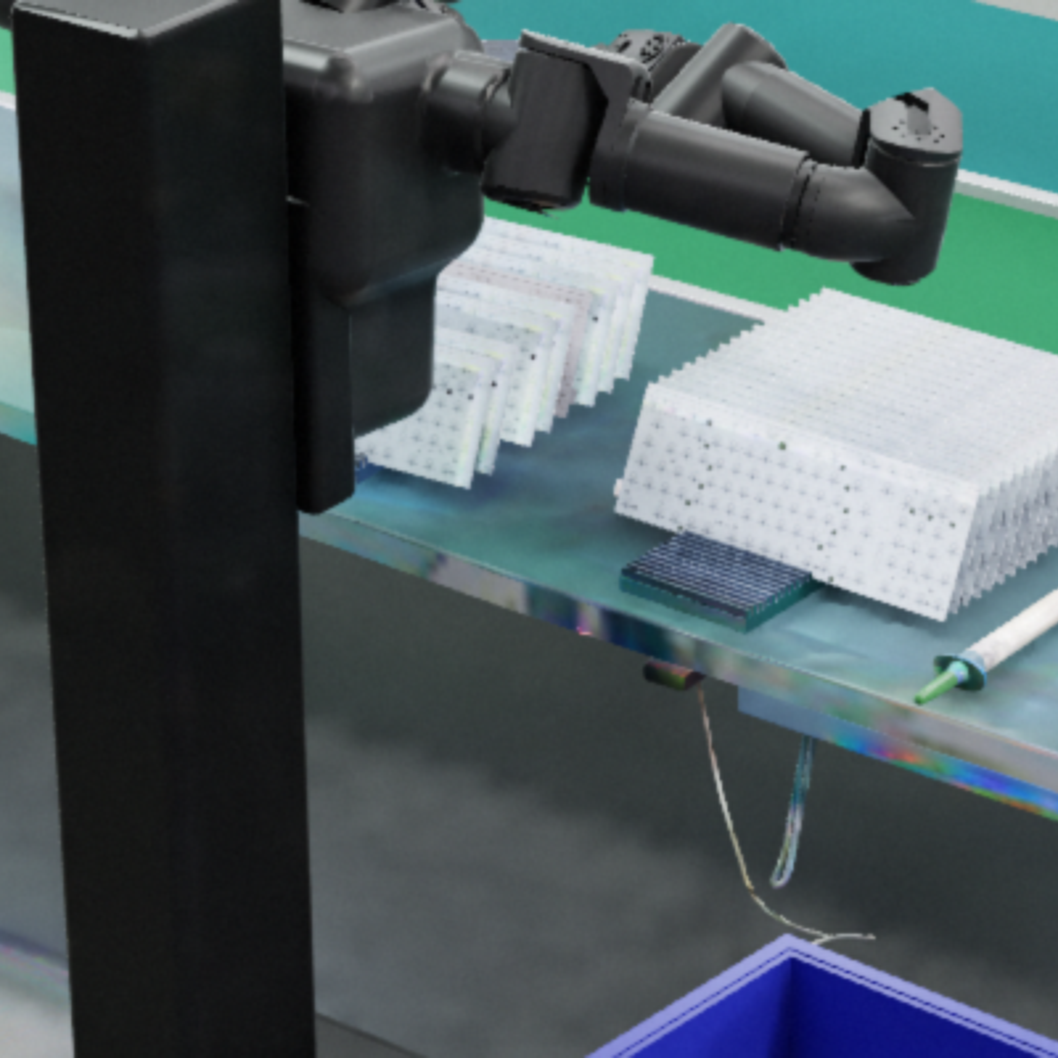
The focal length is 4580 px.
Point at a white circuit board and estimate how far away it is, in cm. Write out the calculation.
Position in the image: (673, 453)
Opposite edges: (777, 560), (817, 436)
Size in pixels = √((817 - 777)² + (560 - 436)²) = 130 px
Actual size ≈ 12.0 cm
Depth = focal length × actual size / size in pixels = 4580 × 12.0 / 130 = 422.8 cm
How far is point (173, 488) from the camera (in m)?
3.776
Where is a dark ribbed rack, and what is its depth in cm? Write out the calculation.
Position in the image: (699, 585)
Opposite edges: (640, 556), (790, 606)
Size in pixels = √((790 - 640)² + (606 - 556)²) = 158 px
Actual size ≈ 15.2 cm
Depth = focal length × actual size / size in pixels = 4580 × 15.2 / 158 = 440.6 cm
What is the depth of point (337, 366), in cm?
388.2
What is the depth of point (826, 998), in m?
2.983
